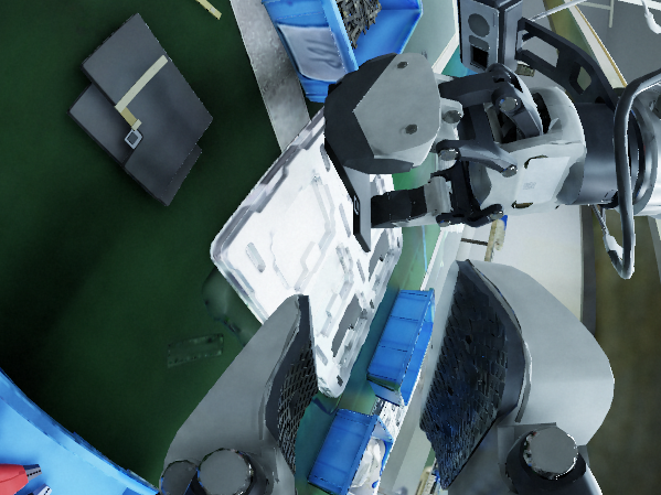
How far do the fingertips need to slide left or right to match up with the battery at (103, 125) in centimeters? Return JSON. Use signs: + is right. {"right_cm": -12.8}
The battery at (103, 125): still ahead of the fingertips after they advance 16 cm in the direction they face? Return JSON. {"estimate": false}
please estimate depth for point (352, 167)
Report lengths in centimeters. Return JSON. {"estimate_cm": 14.2}
